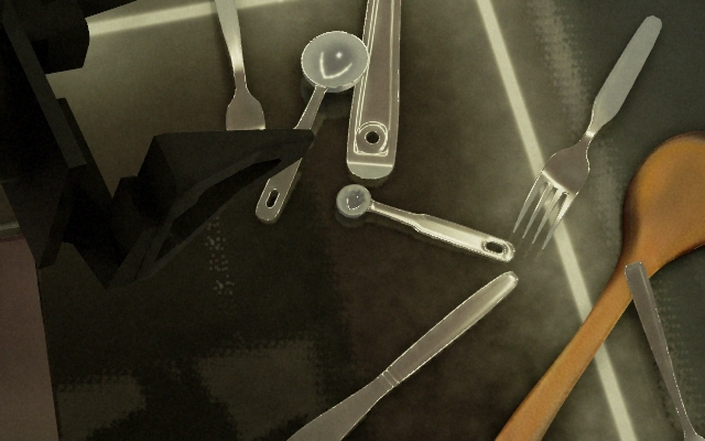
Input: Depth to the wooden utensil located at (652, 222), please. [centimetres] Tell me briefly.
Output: 67.2 centimetres.
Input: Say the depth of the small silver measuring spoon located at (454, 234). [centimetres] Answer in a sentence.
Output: It's 66.6 centimetres away.
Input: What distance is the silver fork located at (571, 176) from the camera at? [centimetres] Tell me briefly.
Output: About 68.4 centimetres from the camera.
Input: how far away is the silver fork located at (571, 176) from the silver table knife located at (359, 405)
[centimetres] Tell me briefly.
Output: Looks like 19.4 centimetres.
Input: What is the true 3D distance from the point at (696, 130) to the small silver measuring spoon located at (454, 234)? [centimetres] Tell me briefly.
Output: Around 17.5 centimetres.
